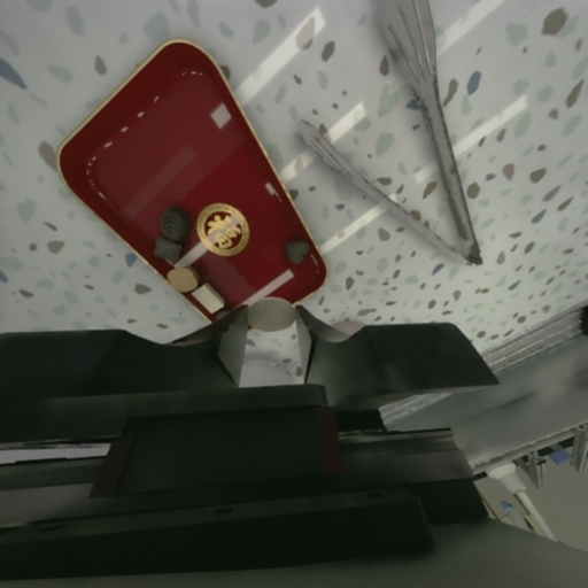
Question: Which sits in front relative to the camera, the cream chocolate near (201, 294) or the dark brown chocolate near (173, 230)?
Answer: the dark brown chocolate

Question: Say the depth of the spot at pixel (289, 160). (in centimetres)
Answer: 18.6 centimetres

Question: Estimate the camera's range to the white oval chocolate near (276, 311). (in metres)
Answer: 0.145 metres

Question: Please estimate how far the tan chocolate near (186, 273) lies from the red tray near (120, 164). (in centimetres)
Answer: 11.3 centimetres

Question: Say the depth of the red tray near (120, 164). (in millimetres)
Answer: 171 millimetres

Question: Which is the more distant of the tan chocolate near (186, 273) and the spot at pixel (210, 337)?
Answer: the tan chocolate near (186, 273)

